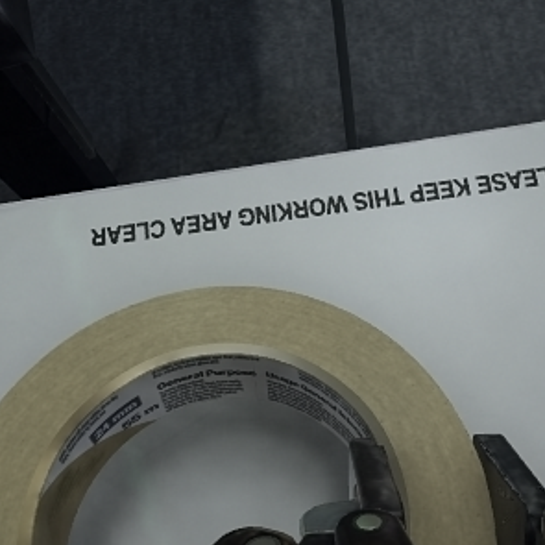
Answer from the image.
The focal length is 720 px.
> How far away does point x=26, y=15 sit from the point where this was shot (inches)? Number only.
14.0
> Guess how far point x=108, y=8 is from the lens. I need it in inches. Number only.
46.8
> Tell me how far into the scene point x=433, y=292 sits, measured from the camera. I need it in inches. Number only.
8.7
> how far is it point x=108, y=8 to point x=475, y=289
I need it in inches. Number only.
43.8
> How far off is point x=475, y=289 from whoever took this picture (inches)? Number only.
8.7
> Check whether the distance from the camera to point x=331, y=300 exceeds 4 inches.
yes
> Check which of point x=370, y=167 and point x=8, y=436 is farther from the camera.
point x=370, y=167
